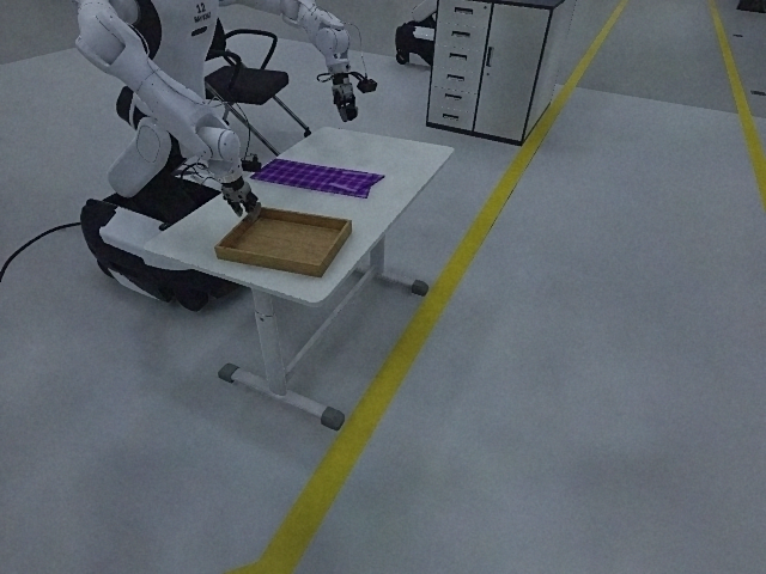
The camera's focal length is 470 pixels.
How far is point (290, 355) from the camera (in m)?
1.85
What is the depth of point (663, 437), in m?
1.62
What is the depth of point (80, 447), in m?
1.52
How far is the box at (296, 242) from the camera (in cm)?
132.2
